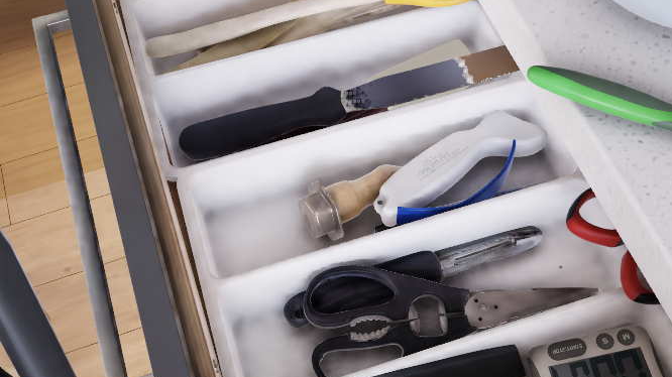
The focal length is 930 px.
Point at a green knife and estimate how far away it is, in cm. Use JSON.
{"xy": [589, 85], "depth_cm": 53.8}
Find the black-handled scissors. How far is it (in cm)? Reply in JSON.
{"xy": [409, 289], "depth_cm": 62.8}
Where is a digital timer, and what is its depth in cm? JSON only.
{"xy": [583, 376], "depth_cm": 60.0}
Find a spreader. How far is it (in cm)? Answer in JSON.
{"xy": [433, 77], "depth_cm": 71.6}
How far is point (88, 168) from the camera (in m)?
1.65
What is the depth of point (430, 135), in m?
0.71
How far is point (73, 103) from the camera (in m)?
1.74
